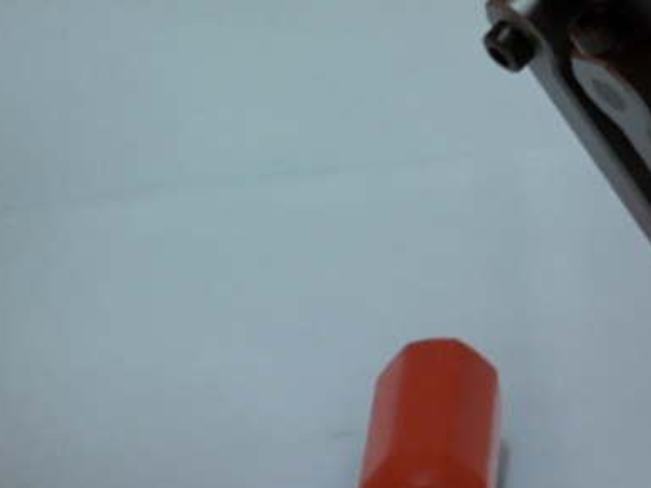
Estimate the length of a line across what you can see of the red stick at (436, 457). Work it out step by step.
Actual span ~ 1.9 cm
Endpoints: (364, 450), (498, 463)
Span in the image = sqrt((498 - 364)**2 + (463 - 450)**2) = 135 px
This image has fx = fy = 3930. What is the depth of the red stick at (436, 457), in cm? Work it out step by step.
Depth = focal length * actual span / span in the image = 3930 * 1.9 / 135 = 55.3 cm
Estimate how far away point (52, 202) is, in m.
0.681
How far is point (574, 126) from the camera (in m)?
0.418
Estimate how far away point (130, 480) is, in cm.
57.0
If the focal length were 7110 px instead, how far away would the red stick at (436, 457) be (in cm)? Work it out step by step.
Depth = focal length * actual span / span in the image = 7110 * 1.9 / 135 = 100.1 cm
